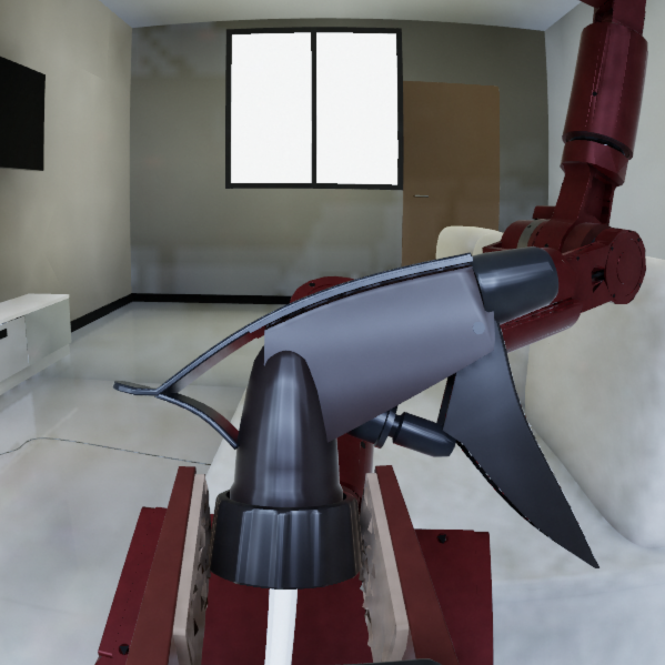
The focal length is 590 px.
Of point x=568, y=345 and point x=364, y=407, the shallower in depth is point x=364, y=407.
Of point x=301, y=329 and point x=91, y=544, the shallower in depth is point x=301, y=329.
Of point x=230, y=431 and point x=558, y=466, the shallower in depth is point x=230, y=431.
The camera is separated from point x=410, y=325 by 11.5 cm.
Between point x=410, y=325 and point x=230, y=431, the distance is 4.2 cm.
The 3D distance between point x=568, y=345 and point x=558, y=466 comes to 23.7 cm.
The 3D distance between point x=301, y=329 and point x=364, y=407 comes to 2.0 cm.
